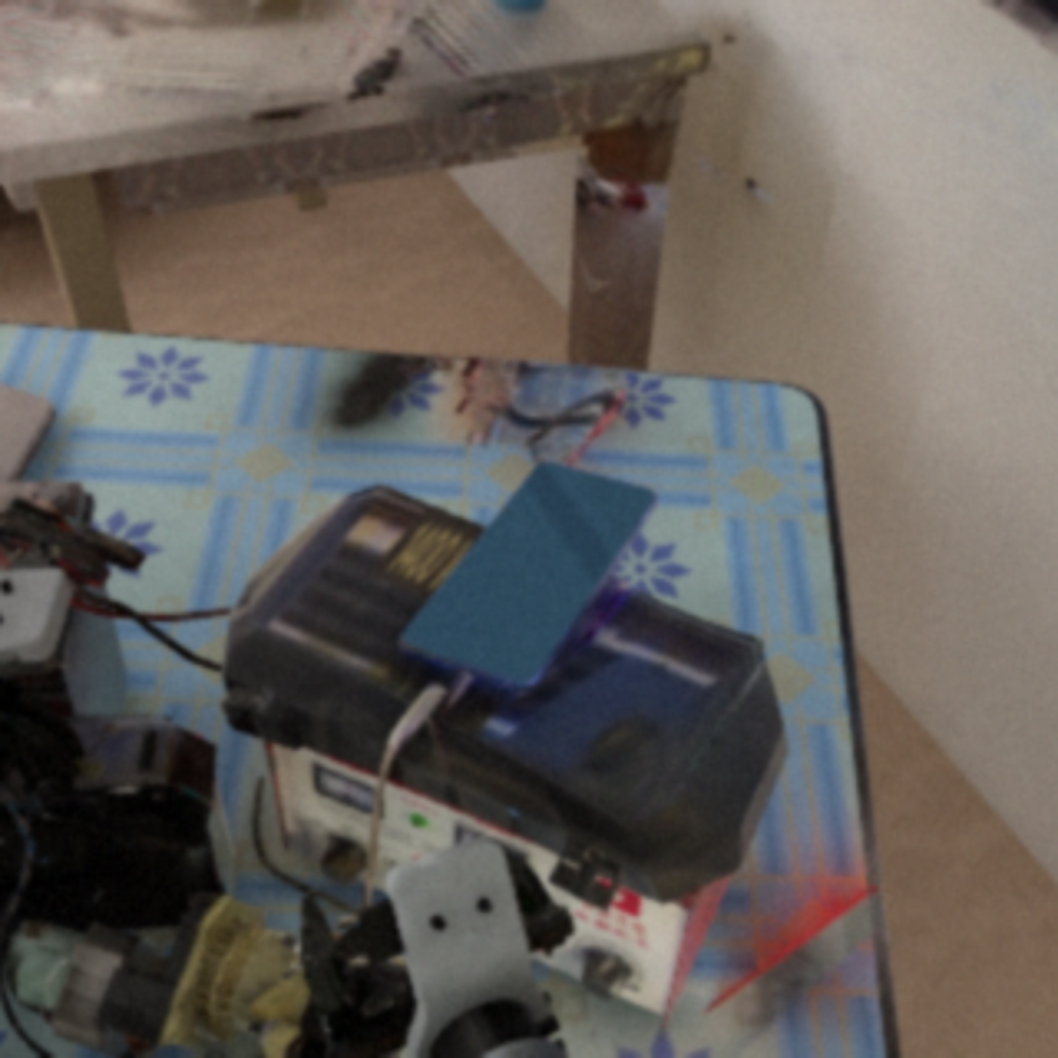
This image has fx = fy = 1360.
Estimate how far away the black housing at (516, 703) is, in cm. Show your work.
True size ~ 33.4 cm
Edge pixels: (245, 586), (763, 810)
Apparent size = sqrt((763 - 245)**2 + (810 - 586)**2) = 564 px
Distance from the camera = focal length * true size / apparent size = 1360 * 33.4 / 564 = 80.5 cm
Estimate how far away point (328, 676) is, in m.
0.78
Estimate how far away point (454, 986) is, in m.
0.56
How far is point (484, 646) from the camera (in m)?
0.79
